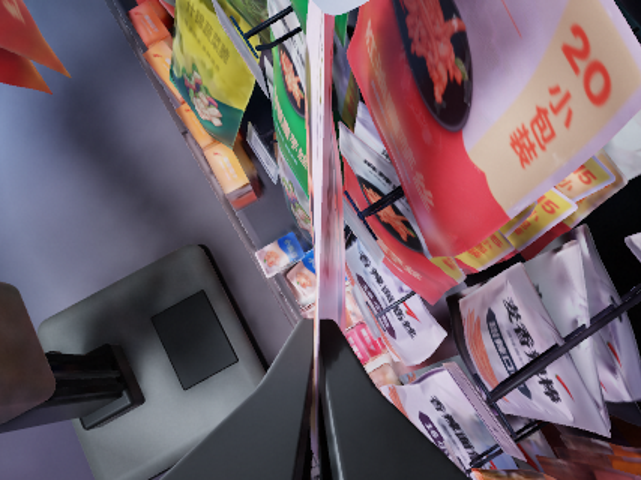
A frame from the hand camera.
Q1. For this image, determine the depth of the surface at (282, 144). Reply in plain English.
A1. 719mm, roughly.

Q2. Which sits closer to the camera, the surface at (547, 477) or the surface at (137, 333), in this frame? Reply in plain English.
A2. The surface at (547, 477) is closer to the camera.

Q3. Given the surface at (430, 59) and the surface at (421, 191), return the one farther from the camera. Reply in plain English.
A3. It's the surface at (421, 191).

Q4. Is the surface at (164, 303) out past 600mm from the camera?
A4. yep

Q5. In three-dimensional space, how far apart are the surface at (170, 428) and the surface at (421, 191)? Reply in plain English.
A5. Looks like 1142mm.

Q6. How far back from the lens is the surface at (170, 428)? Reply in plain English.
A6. The surface at (170, 428) sits about 1263mm away.

